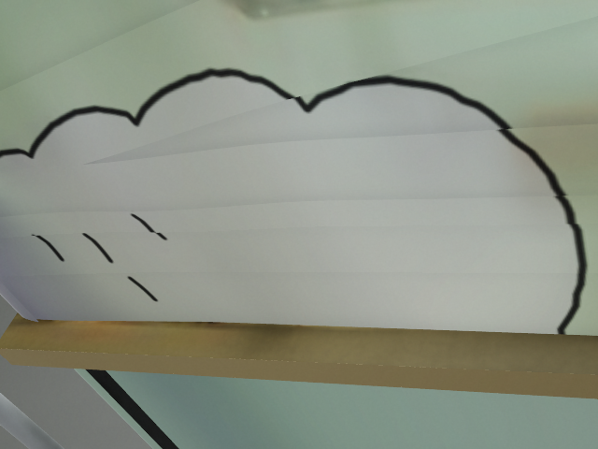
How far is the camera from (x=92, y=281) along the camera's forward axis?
53.2cm

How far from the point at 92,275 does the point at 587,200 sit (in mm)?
354

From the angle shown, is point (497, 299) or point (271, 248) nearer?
point (497, 299)

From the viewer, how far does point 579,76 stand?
28.3 centimetres

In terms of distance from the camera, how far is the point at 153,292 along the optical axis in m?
0.52

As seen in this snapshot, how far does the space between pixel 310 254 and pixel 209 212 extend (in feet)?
0.21

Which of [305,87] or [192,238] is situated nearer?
[305,87]

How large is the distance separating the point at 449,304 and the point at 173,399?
325 mm

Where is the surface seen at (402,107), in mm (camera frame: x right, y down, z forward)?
(48, -54, 326)

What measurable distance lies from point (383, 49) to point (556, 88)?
0.07 m

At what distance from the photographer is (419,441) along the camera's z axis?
567 millimetres

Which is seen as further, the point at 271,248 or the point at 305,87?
the point at 271,248

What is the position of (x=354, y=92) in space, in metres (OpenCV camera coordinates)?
(0.026, -0.062, 0.331)

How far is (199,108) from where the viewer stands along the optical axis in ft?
1.22

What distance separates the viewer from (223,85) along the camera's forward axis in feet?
1.17

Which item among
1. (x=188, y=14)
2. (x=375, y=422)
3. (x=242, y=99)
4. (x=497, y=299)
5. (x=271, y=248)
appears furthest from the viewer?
(x=375, y=422)

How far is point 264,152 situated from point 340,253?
81mm

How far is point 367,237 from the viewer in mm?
399

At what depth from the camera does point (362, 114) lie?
1.107ft

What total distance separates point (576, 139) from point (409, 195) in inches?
3.51

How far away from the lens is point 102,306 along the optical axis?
55.6 cm

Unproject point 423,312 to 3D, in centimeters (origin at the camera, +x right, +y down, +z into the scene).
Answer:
(7.7, 5.5, 43.8)

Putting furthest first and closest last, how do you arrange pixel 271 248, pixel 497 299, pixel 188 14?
pixel 271 248 → pixel 497 299 → pixel 188 14
